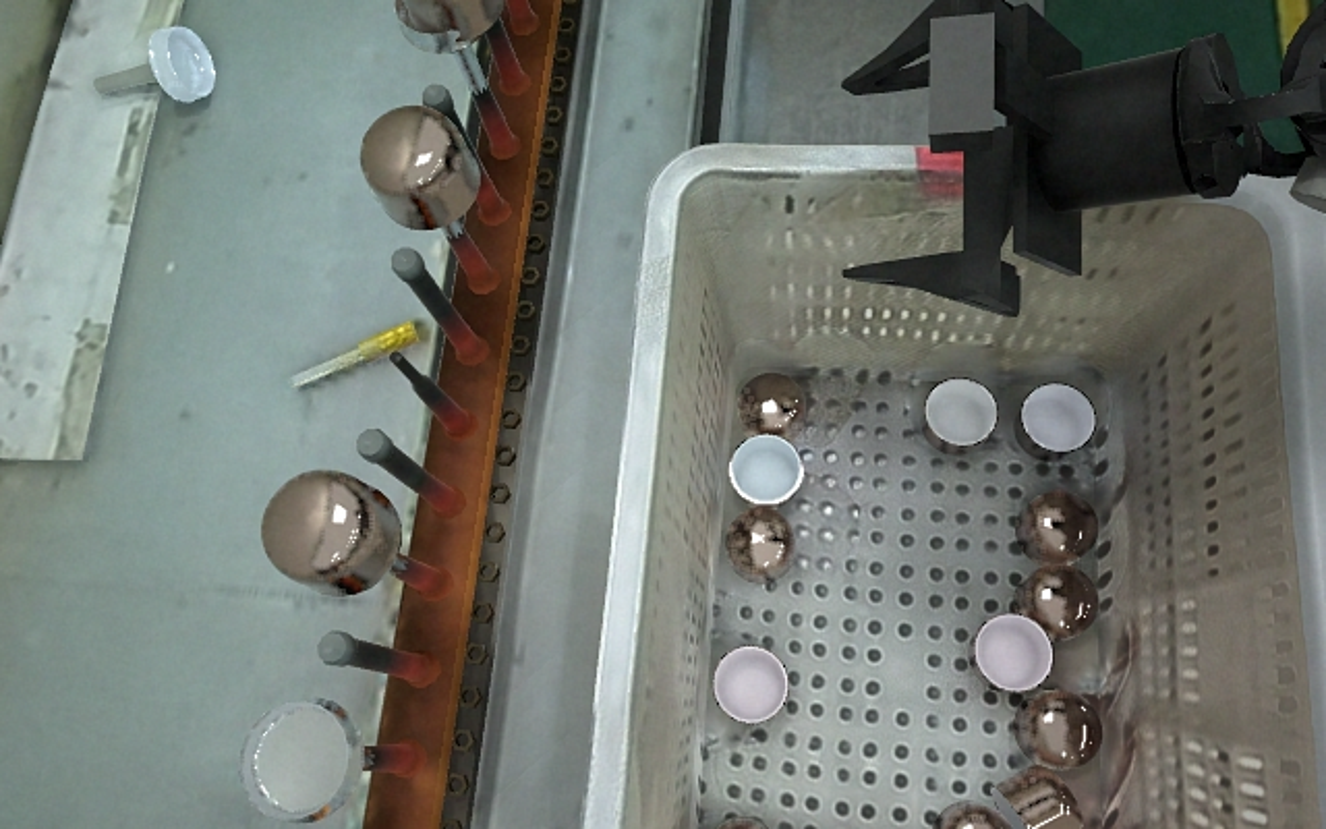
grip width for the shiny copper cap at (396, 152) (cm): 5
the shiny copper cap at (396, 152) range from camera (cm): 52
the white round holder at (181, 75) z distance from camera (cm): 79
